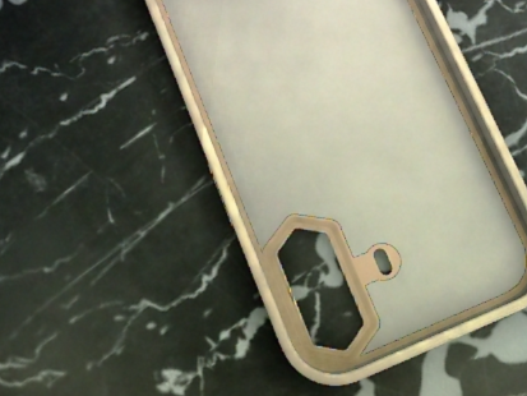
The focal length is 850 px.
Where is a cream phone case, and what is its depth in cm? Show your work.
Position in the image: (365, 47)
Endpoints: (204, 149), (455, 42)
Apparent span = √((455 - 204)² + (149 - 42)²) = 273 px
Physical span ≈ 7.6 cm
Depth = focal length · physical span / apparent span = 850 · 7.6 / 273 = 23.7 cm
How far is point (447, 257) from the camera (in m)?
0.229
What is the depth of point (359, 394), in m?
0.224
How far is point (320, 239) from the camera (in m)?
0.234
